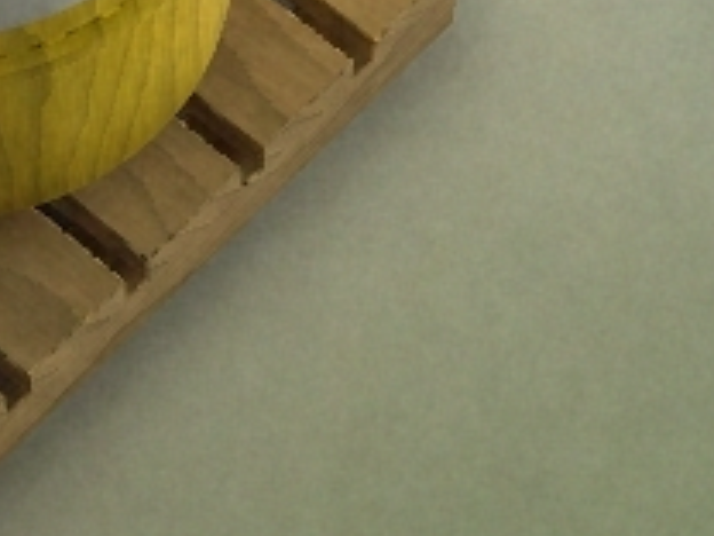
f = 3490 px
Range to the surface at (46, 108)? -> 33 centimeters.
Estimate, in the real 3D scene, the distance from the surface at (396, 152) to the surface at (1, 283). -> 5 centimeters.
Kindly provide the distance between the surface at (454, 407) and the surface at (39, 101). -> 6 centimeters.
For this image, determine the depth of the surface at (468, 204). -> 36 centimeters.
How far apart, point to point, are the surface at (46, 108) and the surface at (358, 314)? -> 5 centimeters.
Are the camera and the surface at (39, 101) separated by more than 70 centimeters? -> No.
